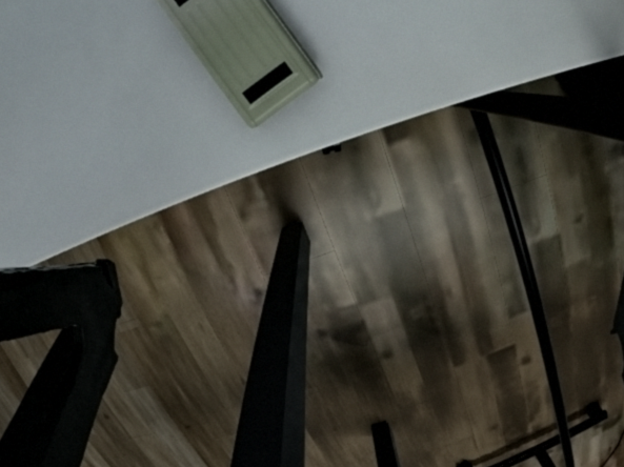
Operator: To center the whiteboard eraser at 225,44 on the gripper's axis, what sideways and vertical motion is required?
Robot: 8.2 cm left; 4.8 cm up
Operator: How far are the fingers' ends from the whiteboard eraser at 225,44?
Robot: 21.6 cm
